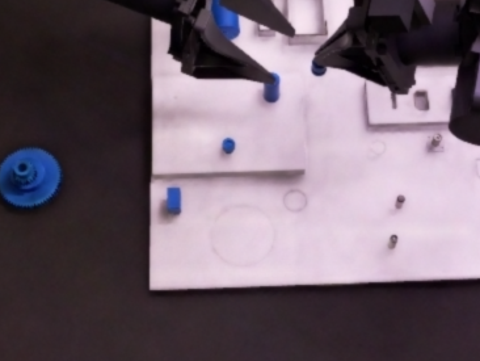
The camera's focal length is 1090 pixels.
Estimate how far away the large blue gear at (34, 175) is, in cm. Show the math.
Physical size ≈ 6.2 cm
Edges: (0, 193), (58, 164)
Apparent size = √((58 − 0)² + (193 − 164)²) = 65 px
Distance from the camera = focal length × physical size ÷ apparent size = 1090 × 6.2 ÷ 65 = 104.0 cm
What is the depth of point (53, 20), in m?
1.15
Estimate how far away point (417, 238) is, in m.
1.05
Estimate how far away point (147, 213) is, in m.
1.06
